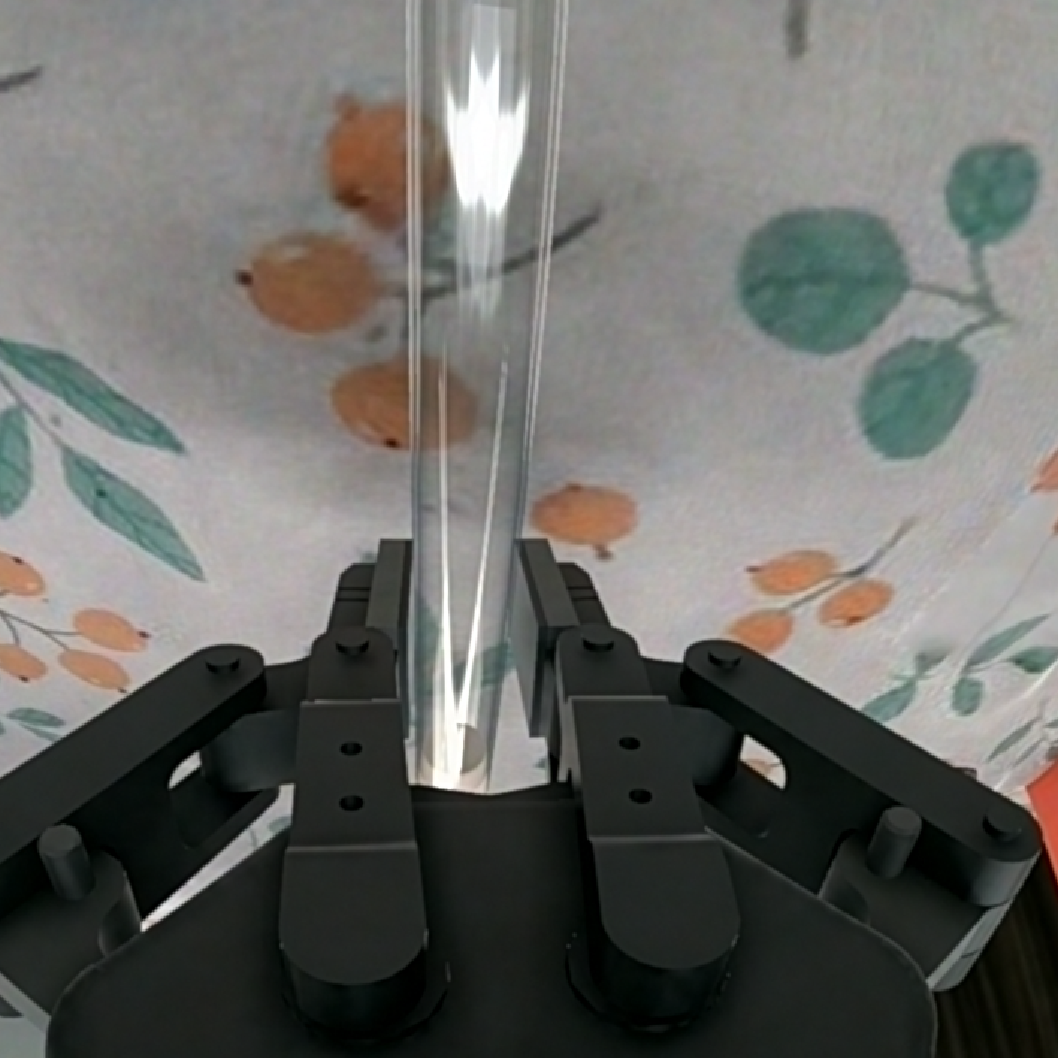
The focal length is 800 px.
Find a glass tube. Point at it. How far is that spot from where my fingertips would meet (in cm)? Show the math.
Where the fingertips would meet: at (463, 598), depth: about 15.3 cm
Glass tube: at (468, 371), depth: about 11.0 cm
Ahead = object depth - fingertip depth = 11.0 - 15.3 = -4.3 cm
Right of the fingertips: about -0.1 cm
Down from the fingertips: about -3.9 cm
Straight-line distance = sqrt(ahead^2 + right^2 + down^2) = sqrt((-4.3)^2 + (-0.1)^2 + (-3.9)^2) = 5.8 cm
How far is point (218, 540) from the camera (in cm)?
17.6
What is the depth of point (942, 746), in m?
0.259
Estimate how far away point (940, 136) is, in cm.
11.2
